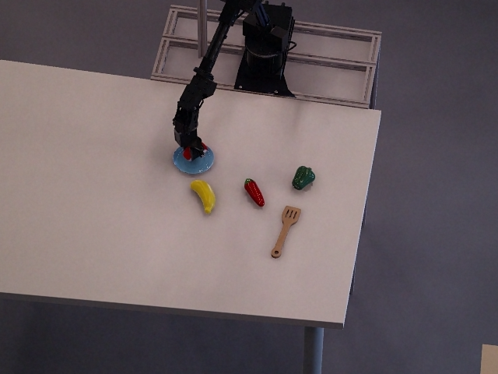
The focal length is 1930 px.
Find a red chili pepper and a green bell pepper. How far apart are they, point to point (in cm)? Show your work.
Red chili pepper: pixel (254, 195), depth ≈ 433.2 cm
Green bell pepper: pixel (303, 173), depth ≈ 435.2 cm
Gap across the image ≈ 12.0 cm
Depth gap = 435.2 − 433.2 = 2.0 cm
Distance = √(gap across the image² + depth gap²) = √(12.0² + 2.0²) = 12.2 cm
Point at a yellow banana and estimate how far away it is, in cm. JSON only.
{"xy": [204, 188], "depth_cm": 433.3}
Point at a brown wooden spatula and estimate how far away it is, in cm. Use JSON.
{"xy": [282, 234], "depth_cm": 428.2}
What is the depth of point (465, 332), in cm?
502.5
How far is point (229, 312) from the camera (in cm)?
415.5
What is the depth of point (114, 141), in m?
4.46
